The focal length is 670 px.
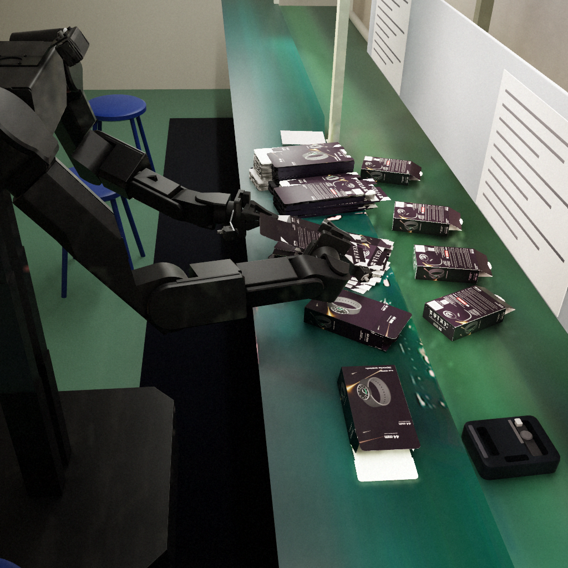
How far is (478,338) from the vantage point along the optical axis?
4.793ft

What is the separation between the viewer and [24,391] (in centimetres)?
144.0

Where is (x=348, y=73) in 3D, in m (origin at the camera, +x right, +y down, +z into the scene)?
(0.291, -0.948, 3.001)

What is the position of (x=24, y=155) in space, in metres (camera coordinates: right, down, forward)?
(-0.373, -0.185, 0.956)

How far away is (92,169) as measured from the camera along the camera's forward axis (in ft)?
5.271

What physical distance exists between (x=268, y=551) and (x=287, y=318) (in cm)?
75.6

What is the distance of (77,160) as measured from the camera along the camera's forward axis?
5.219ft

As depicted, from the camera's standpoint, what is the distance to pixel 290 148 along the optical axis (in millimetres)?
1960

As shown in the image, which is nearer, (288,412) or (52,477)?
(288,412)

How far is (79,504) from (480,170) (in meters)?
1.227

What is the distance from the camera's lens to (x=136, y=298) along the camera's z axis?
109.4cm

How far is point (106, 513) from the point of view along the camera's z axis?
1605 millimetres

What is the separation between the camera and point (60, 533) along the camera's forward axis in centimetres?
155.7

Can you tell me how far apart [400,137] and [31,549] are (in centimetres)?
174.1

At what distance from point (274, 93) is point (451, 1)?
0.768 meters

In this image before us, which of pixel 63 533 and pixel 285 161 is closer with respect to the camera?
pixel 63 533

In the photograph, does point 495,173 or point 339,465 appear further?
point 339,465

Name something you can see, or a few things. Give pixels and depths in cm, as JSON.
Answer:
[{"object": "open dark purple box", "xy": [374, 320], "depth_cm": 135.9}, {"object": "dark purple cardboard box", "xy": [389, 429], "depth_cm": 111.4}]
